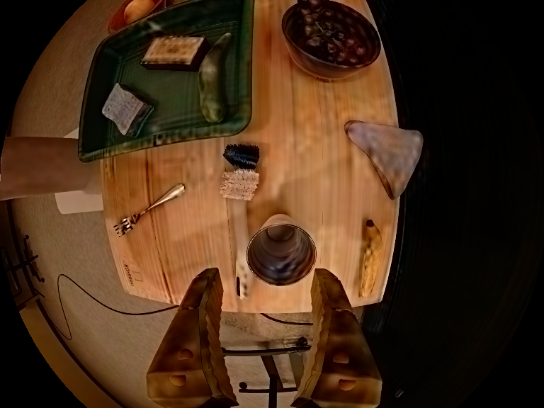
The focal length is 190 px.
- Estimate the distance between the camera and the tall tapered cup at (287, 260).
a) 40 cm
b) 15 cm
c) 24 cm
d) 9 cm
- c
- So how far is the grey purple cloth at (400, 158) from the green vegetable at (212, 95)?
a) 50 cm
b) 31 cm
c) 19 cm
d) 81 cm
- b
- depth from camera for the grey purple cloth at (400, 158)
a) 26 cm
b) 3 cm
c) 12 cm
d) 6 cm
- a
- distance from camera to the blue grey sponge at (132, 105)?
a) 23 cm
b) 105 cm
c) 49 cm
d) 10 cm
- a
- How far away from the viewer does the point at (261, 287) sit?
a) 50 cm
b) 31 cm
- b
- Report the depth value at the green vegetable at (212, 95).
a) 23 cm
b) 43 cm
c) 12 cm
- a
